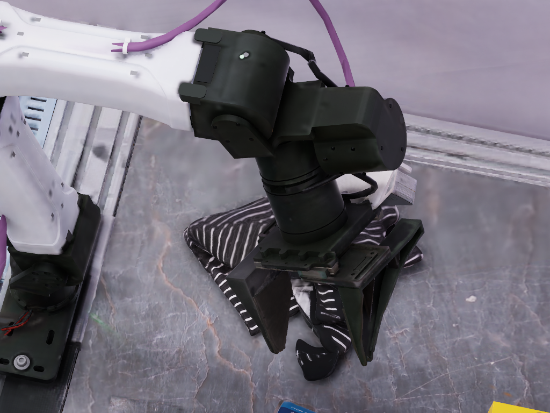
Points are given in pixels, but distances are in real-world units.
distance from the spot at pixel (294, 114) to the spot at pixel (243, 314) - 0.44 metres
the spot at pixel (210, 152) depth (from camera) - 1.87 metres
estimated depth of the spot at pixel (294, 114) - 1.37 metres
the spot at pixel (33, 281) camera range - 1.66 metres
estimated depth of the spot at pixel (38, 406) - 1.72 metres
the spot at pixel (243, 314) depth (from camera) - 1.77 metres
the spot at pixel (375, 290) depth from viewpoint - 1.44 metres
